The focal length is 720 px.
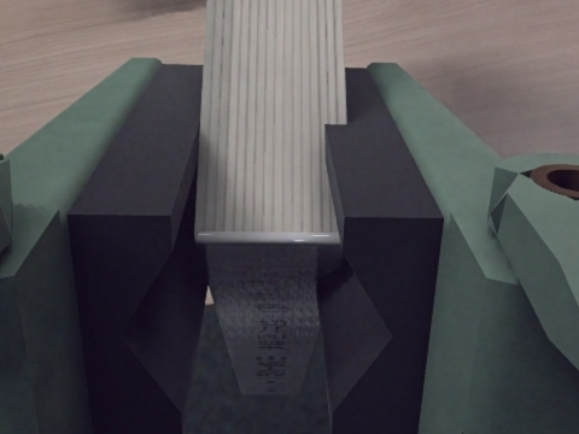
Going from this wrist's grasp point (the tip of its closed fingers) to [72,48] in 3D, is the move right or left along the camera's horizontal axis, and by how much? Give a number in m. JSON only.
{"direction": "left", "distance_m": 0.109}

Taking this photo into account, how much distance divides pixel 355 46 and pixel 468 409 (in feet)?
0.946

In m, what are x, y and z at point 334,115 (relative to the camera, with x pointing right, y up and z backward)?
(0.005, 0.011, -0.074)

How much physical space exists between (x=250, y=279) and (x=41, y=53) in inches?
13.34

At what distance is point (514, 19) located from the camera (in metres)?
0.299

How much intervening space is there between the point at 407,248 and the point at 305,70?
0.029 m

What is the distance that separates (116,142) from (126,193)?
1.3 cm

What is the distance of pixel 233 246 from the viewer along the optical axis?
7.0 centimetres

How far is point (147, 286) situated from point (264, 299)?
0.036m

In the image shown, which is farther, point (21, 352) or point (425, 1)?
point (425, 1)

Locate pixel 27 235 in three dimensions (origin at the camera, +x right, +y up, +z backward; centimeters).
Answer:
(-1.7, -0.1, -4.7)

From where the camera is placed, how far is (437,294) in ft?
0.181

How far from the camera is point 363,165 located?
0.063m

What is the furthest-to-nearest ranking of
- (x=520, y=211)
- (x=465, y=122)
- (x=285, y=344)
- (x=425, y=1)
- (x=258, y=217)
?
(x=425, y=1) → (x=465, y=122) → (x=285, y=344) → (x=258, y=217) → (x=520, y=211)

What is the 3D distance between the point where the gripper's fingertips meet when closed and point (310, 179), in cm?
3.0

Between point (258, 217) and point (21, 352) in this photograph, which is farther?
point (258, 217)

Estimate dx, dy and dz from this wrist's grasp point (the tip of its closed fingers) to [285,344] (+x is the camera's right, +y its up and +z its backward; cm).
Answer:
(0.3, -3.1, -1.9)

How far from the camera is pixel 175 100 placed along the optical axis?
0.266 ft

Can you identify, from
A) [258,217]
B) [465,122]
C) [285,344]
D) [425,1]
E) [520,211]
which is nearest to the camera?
[520,211]

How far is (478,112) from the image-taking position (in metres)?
0.292

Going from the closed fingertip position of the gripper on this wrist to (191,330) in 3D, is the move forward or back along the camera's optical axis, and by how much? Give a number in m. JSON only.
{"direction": "back", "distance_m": 0.030}

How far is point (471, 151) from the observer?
0.064 metres

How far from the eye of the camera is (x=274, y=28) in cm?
7.8

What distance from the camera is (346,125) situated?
0.074 metres

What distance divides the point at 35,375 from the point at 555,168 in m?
0.036

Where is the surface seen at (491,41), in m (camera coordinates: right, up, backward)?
(0.085, 0.074, -0.299)

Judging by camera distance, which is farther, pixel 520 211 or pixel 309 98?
pixel 309 98
